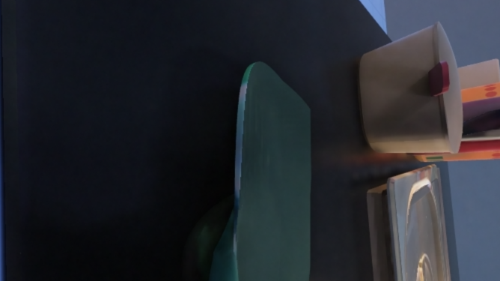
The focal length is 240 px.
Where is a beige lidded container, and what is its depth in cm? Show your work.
Position in the image: (401, 100)
Edges: (393, 42), (407, 152)
Size in the image = sqrt((407 - 393)**2 + (152 - 42)**2) = 111 px
Physical size ~ 9.3 cm
Depth = focal length * physical size / size in the image = 240 * 9.3 / 111 = 20.1 cm
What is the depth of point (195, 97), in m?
0.10
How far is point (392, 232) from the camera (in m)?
0.19
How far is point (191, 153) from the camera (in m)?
0.09
